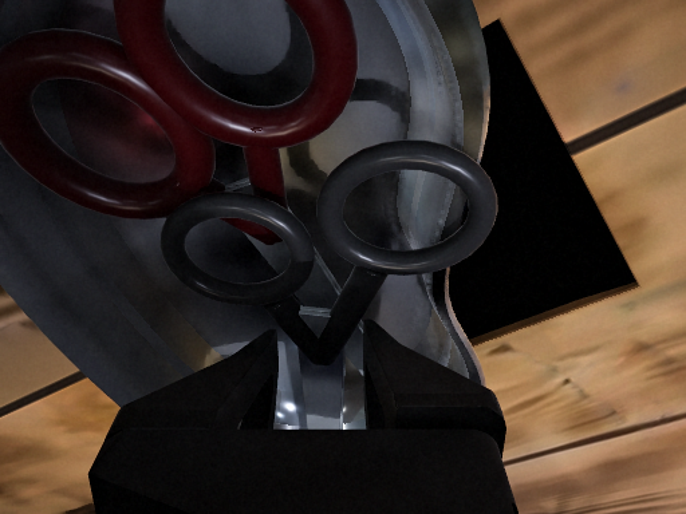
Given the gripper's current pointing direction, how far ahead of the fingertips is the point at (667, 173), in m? ~0.006 m
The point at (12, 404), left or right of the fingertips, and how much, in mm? 136 mm left
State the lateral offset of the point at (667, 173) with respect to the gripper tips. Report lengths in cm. 9.8 cm right
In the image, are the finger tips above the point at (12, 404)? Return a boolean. true
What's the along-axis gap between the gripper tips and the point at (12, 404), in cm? ~5.2 cm
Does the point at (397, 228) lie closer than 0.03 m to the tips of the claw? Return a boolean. false
